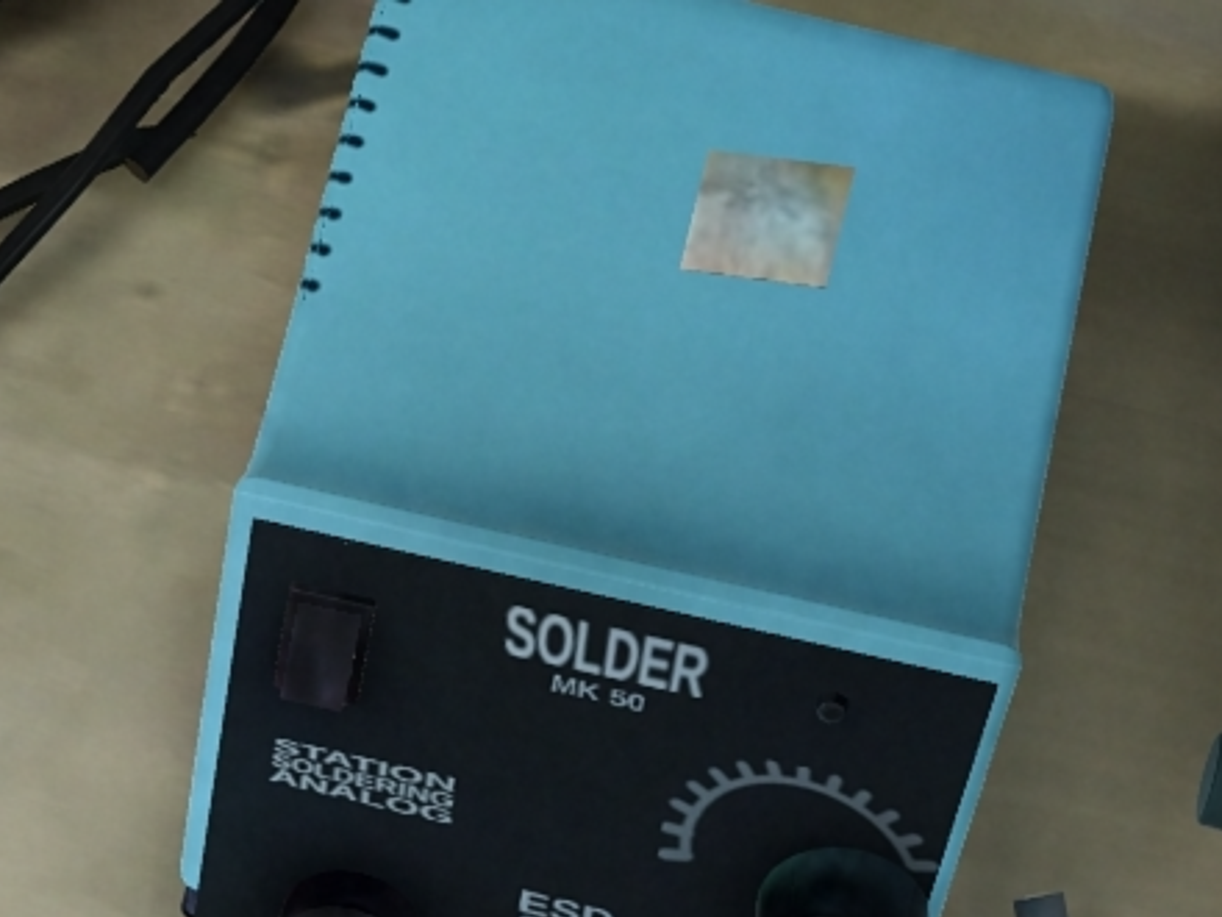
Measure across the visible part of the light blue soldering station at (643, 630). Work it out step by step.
Physical size ≈ 11.0 cm
Edges: (225, 560), (1013, 692)
Apparent size = √((1013 - 225)² + (692 - 560)²) = 799 px
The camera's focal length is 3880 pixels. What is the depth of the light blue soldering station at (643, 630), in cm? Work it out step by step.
Depth = focal length × physical size / apparent size = 3880 × 11.0 / 799 = 53.4 cm
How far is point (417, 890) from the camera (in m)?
0.571
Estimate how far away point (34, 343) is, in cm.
64.3
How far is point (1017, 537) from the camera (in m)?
0.547
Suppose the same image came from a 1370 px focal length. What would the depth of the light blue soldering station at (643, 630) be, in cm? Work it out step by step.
Depth = focal length × physical size / apparent size = 1370 × 11.0 / 799 = 18.9 cm
